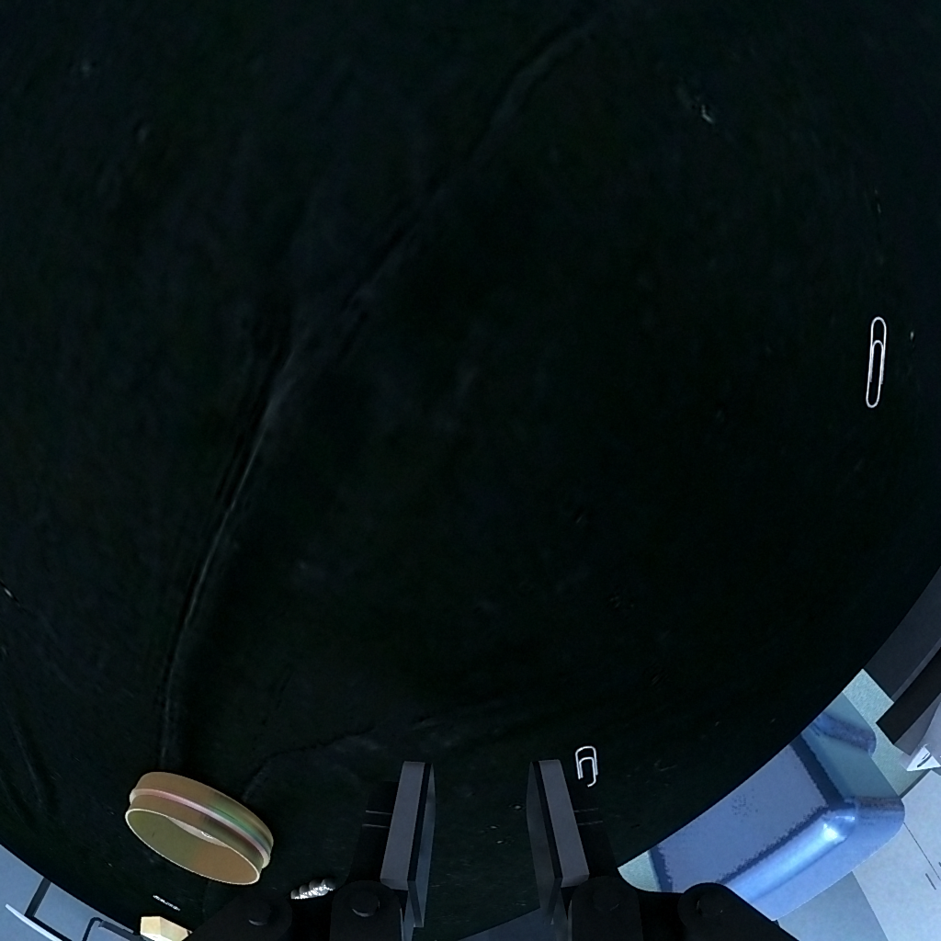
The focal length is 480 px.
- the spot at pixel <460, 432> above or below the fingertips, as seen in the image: above
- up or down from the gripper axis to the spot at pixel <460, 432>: up
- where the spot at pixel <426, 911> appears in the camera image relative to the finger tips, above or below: below
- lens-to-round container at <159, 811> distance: 0.138 meters
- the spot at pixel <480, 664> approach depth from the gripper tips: 0.043 meters
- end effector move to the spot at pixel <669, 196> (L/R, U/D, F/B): 0.045 meters right, 0.144 meters up, 0.024 meters forward
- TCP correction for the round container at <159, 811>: 0.137 meters left, 0.073 meters down
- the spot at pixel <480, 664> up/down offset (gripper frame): 0.015 meters up
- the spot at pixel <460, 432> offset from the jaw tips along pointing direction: 0.032 meters
